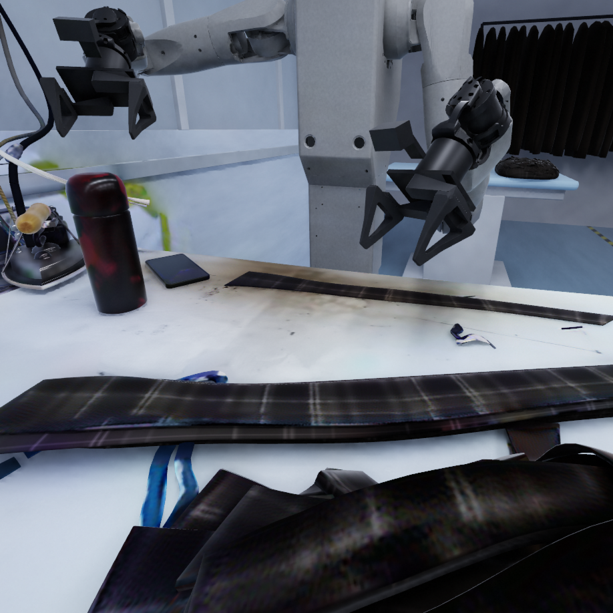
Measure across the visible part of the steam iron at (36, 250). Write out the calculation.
Physical size ≈ 12.3 cm
Edge pixels: (19, 215), (54, 285)
Size in pixels = √((54 − 19)² + (285 − 215)²) = 78 px
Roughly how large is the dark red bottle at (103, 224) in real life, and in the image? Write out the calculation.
Physical size ≈ 20.4 cm
Edge pixels: (90, 172), (127, 312)
Size in pixels = √((127 − 90)² + (312 − 172)²) = 145 px
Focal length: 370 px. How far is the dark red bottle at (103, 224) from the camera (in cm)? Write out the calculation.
Depth = focal length × physical size / size in pixels = 370 × 20.4 / 145 = 52.1 cm
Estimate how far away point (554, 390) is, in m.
0.368
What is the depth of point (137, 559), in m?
0.213
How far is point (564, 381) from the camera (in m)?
0.383
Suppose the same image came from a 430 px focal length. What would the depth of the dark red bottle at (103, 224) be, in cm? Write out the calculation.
Depth = focal length × physical size / size in pixels = 430 × 20.4 / 145 = 60.5 cm
